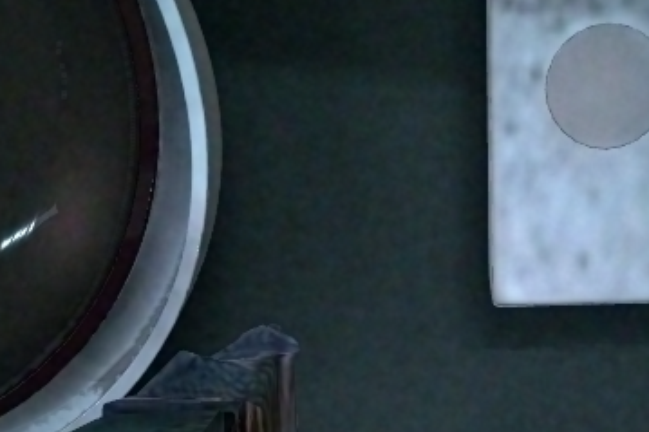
Measured from the fingertips, the small white block at column 564, row 65 is 5.9 cm away.
Depth-wise, along the approach, point column 118, row 219 lies in front of the fingers by 3.9 cm.
In the pointing direction, the distance still to close between the jaws and point column 134, row 367 is 3.3 cm.
To center on point column 118, row 219, the arm must translate left.
